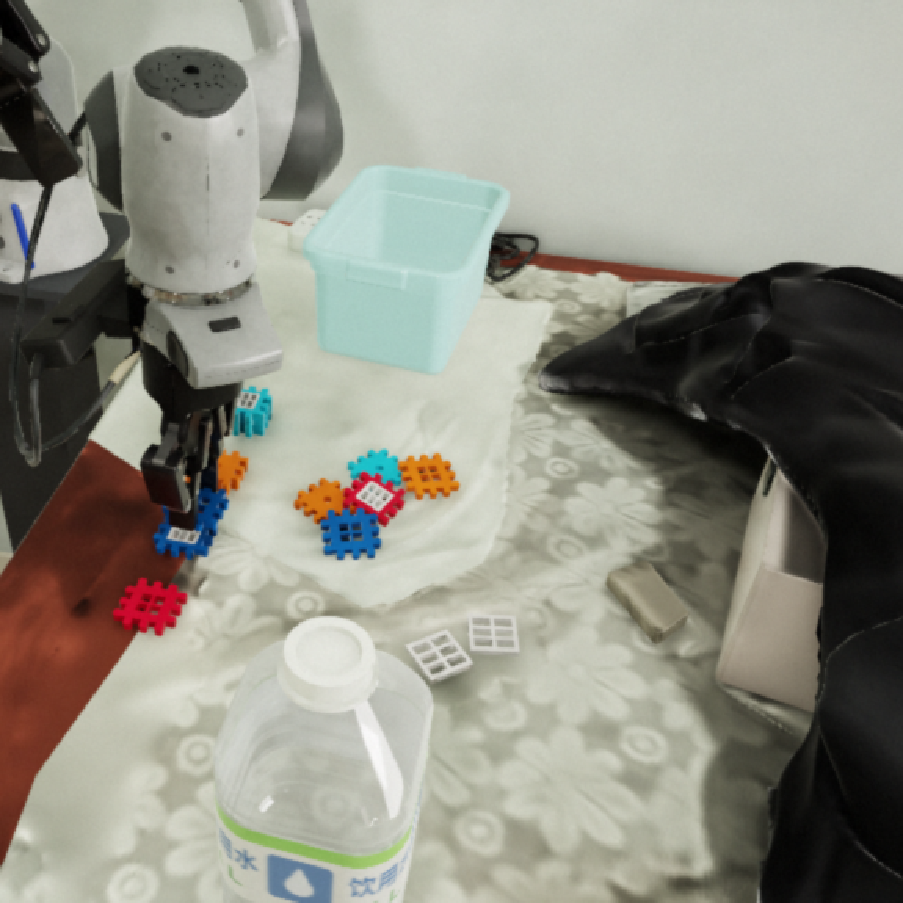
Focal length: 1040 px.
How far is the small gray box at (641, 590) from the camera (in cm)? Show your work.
True span ≈ 6.6 cm
Opposite edges: (622, 567), (674, 631)
Span in pixels = √((674 − 622)² + (631 − 567)²) = 82 px
Depth = focal length × true span ÷ span in pixels = 1040 × 6.6 ÷ 82 = 83.7 cm
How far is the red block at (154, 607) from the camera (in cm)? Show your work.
True span ≈ 5.0 cm
Opposite edges: (119, 601), (181, 613)
Span in pixels = √((181 − 119)² + (613 − 601)²) = 63 px
Depth = focal length × true span ÷ span in pixels = 1040 × 5.0 ÷ 63 = 82.5 cm
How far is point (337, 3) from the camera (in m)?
1.159
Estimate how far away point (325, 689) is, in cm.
48.5
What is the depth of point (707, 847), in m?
0.655
